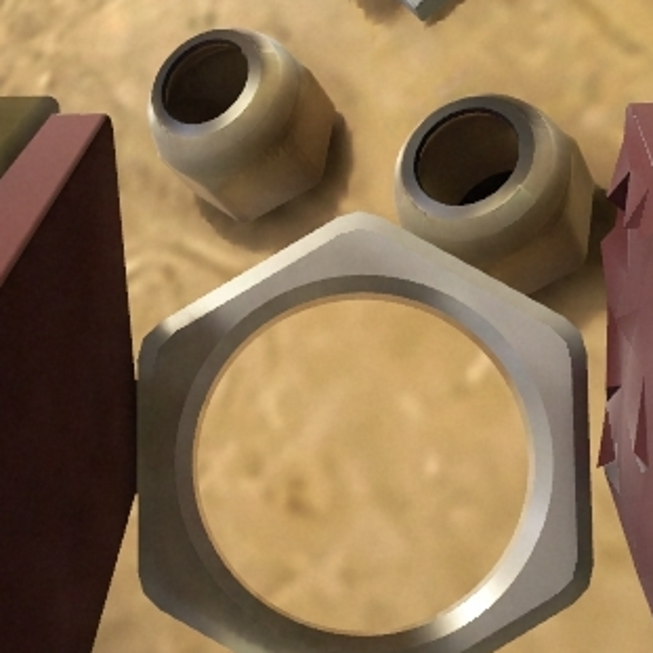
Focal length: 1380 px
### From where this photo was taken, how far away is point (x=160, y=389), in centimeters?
7.8 cm, roughly.

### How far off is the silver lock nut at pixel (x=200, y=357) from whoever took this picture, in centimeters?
Its depth is about 7.8 cm.

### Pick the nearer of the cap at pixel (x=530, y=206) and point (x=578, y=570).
Point (x=578, y=570) is closer.

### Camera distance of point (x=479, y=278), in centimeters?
7.9 cm from the camera.

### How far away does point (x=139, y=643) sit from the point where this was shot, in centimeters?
23.3 cm.

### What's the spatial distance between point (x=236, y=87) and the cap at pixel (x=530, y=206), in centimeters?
About 7.5 cm, straight-line.

